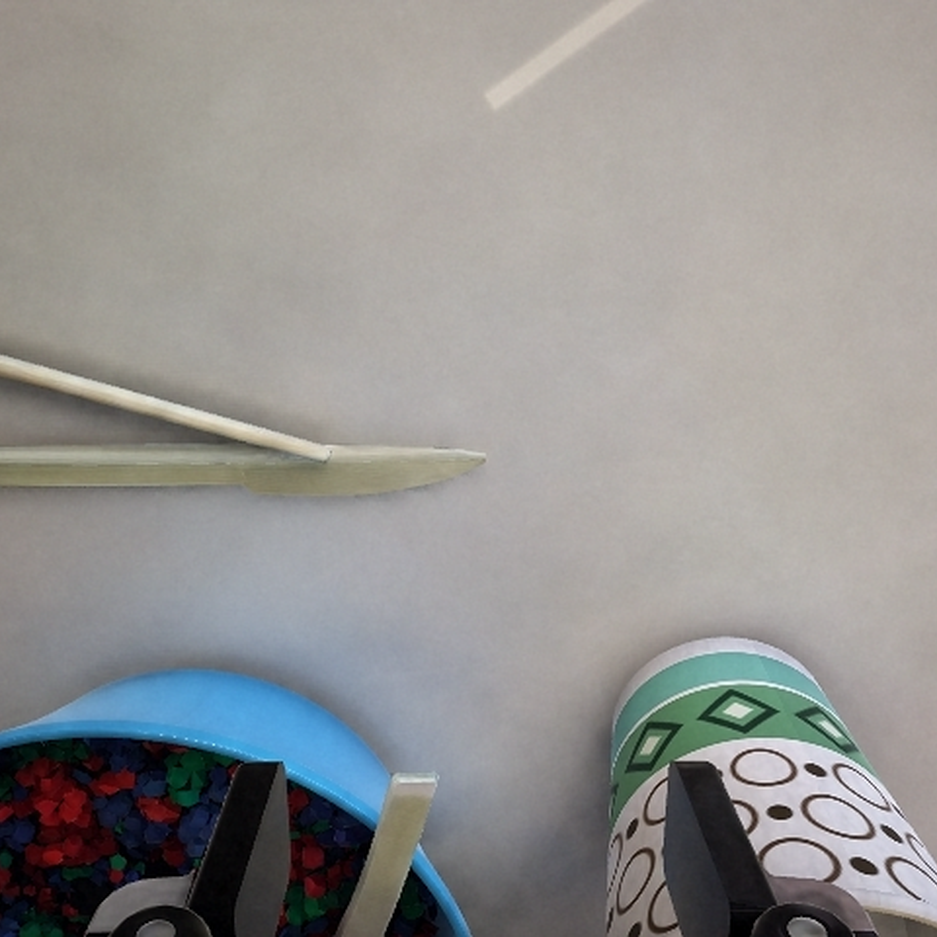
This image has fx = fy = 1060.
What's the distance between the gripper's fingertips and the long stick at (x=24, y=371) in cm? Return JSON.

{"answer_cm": 16.9}

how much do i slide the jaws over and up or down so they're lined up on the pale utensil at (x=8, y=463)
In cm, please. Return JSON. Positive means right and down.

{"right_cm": -12.4, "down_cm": -2.4}

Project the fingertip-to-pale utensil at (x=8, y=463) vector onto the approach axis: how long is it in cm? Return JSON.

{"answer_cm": 12.2}

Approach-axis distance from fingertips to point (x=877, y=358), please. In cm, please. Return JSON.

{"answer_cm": 10.9}

